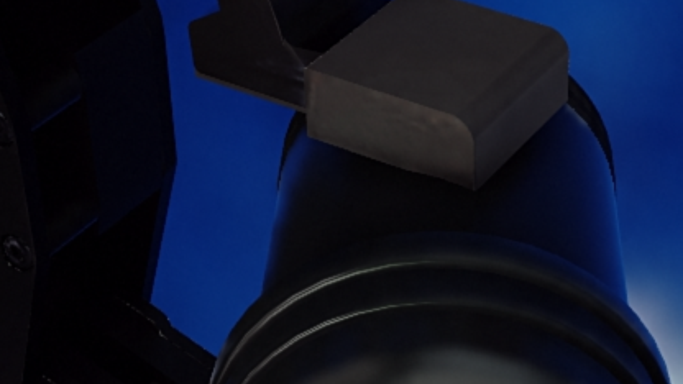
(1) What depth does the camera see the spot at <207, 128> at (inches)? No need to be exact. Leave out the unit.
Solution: 12
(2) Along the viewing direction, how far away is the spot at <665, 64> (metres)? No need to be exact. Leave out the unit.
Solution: 0.28
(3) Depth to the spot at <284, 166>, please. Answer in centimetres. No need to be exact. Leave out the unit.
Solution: 19
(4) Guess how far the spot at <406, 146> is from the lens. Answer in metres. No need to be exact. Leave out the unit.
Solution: 0.16
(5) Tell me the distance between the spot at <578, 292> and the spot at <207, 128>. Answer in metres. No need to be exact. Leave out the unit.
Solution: 0.16
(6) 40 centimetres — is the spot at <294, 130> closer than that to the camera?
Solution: Yes
